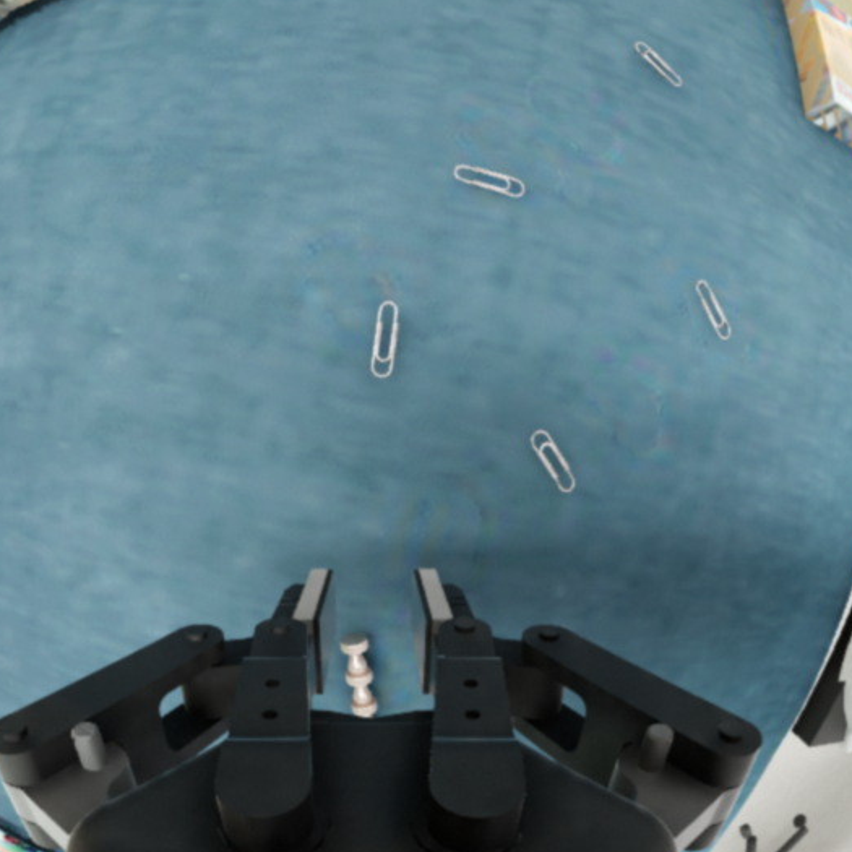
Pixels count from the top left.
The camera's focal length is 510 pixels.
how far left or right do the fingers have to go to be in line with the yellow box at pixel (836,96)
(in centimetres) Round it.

right 23 centimetres

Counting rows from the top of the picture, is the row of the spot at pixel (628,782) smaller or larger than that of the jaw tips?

larger

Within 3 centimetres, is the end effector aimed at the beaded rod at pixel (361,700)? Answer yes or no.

no

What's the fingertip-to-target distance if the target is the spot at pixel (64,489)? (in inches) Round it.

about 6 inches

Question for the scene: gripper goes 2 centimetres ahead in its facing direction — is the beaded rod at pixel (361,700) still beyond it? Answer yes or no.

yes

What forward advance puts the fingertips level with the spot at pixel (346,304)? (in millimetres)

about 51 millimetres

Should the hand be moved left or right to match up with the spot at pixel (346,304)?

left

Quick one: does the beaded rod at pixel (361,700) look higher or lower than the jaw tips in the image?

lower

